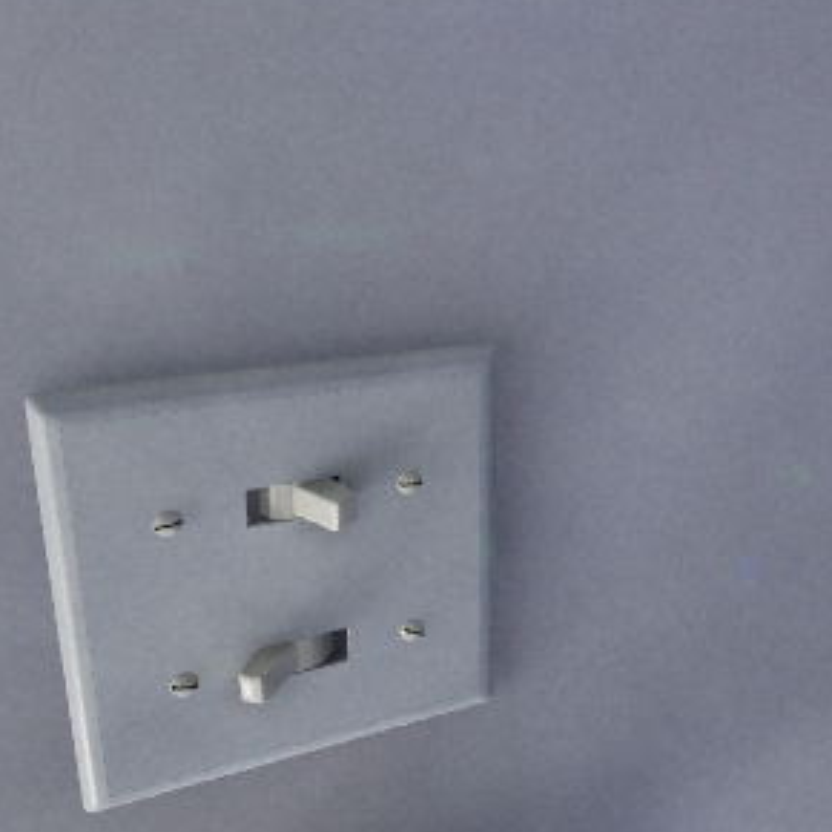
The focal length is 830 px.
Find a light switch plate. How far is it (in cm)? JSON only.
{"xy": [202, 603], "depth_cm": 21.1}
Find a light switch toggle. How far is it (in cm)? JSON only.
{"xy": [337, 500], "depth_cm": 20.6}
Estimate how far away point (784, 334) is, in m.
0.272
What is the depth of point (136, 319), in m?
0.194
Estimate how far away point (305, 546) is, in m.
0.218
